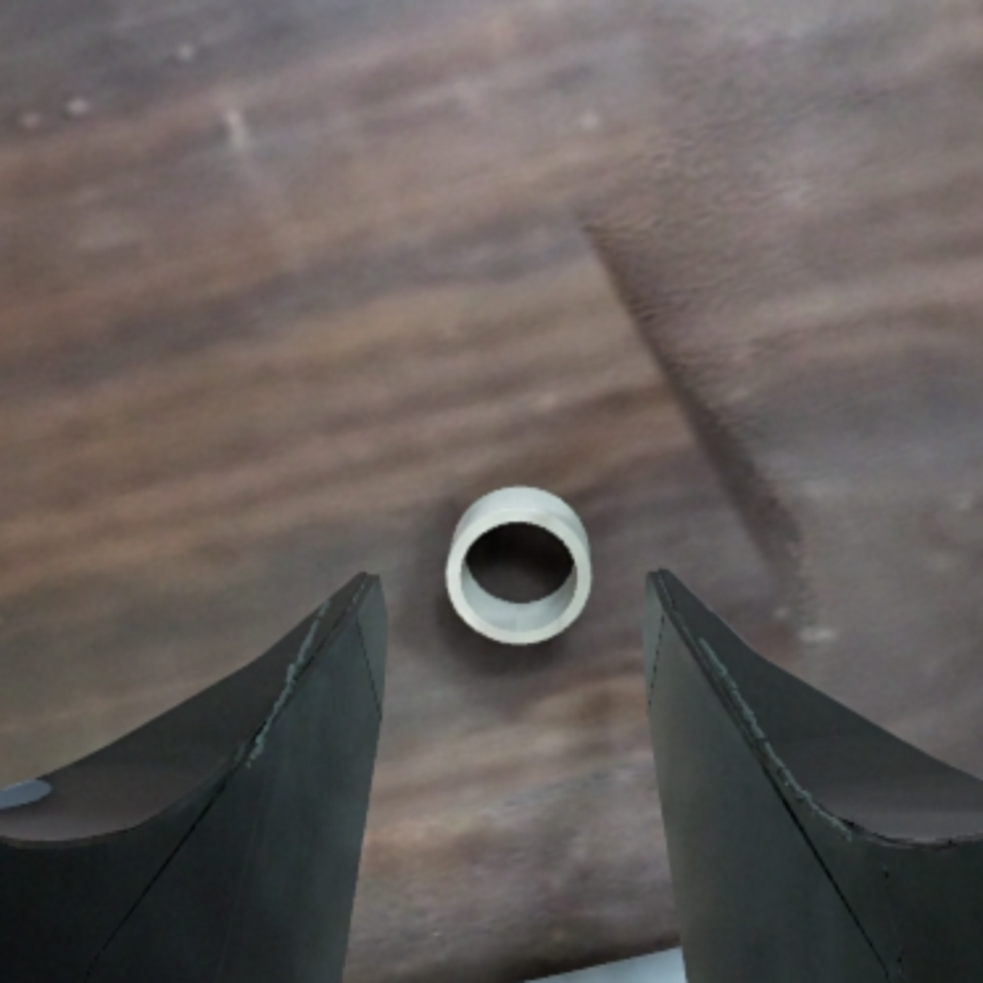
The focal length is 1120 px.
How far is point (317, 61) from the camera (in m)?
0.16
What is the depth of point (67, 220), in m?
0.16
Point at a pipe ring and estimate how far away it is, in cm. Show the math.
Pixel: (515, 502)
Edges: (517, 487), (517, 643)
Span in the image = 643 - 487 = 156 px
True span ~ 2.3 cm
Distance = focal length * true span / span in the image = 1120 * 2.3 / 156 = 16.5 cm
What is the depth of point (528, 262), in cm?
16.4
